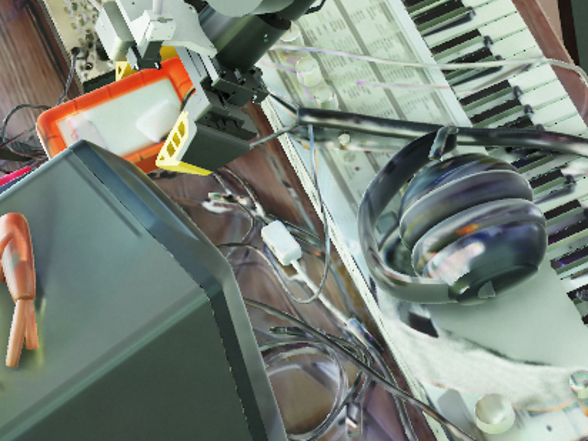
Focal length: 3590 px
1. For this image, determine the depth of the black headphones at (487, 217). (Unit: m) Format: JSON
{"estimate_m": 2.68}
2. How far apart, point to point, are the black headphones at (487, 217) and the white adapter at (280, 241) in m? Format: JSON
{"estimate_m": 0.22}
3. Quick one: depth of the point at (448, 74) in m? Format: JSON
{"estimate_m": 2.86}
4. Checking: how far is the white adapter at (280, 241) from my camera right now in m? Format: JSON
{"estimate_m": 2.83}
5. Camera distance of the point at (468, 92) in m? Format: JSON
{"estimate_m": 2.85}
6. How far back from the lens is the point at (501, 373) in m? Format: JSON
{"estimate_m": 2.69}
